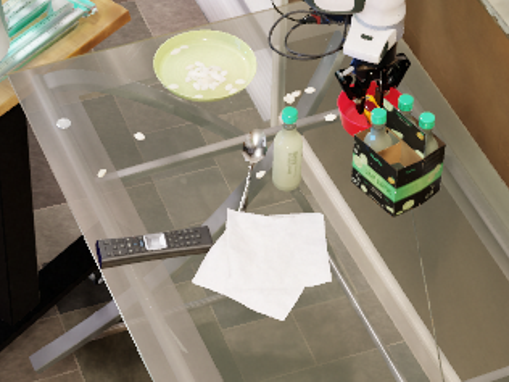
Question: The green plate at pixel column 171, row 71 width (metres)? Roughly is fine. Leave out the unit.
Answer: 0.2

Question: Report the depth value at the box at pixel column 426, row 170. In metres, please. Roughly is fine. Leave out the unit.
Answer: 3.3

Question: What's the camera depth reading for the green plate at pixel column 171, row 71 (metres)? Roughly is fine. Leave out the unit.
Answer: 3.6

